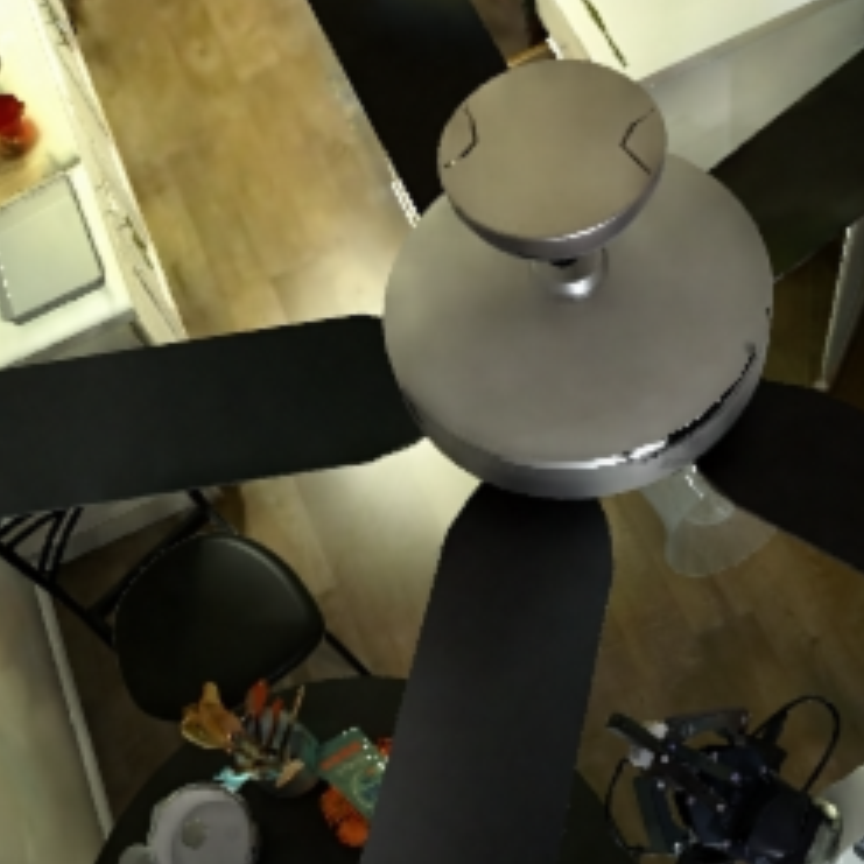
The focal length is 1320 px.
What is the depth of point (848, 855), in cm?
97.4
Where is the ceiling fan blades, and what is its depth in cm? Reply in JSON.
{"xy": [501, 596], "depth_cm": 101.3}
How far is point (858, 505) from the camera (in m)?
0.98
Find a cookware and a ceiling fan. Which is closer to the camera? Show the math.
Cookware: pixel (190, 844), depth ≈ 234.2 cm
Ceiling fan: pixel (638, 351), depth ≈ 94.6 cm
Depths: 94.6 < 234.2
Answer: ceiling fan
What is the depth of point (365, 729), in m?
2.49
